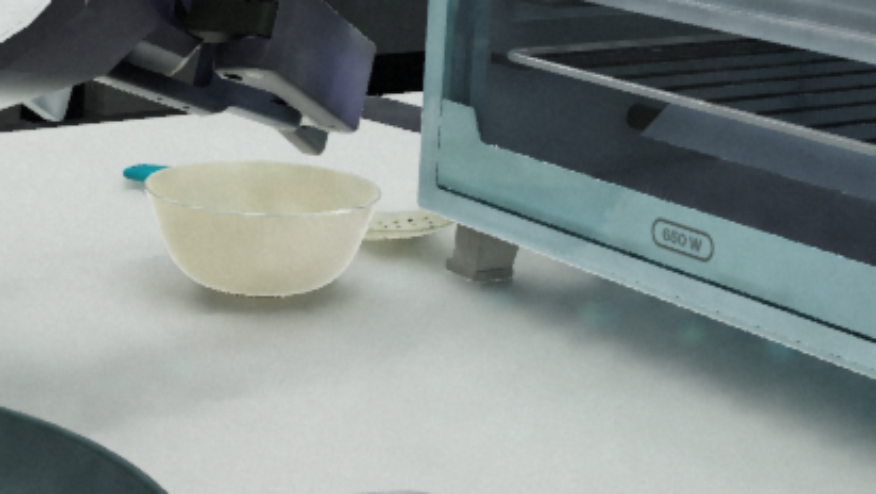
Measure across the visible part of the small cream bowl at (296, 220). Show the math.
True size ≈ 7.1 cm
Edge pixels: (159, 228), (367, 228)
Size in the image = 367 − 159 = 208 px
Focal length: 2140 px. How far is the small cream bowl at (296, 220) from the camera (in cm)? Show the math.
Distance from the camera = focal length × true size ÷ size in the image = 2140 × 7.1 ÷ 208 = 73.0 cm
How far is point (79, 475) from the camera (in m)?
0.49
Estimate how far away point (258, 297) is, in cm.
74.1
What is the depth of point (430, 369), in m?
0.68
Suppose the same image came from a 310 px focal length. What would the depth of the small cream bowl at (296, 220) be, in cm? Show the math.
Distance from the camera = focal length × true size ÷ size in the image = 310 × 7.1 ÷ 208 = 10.6 cm
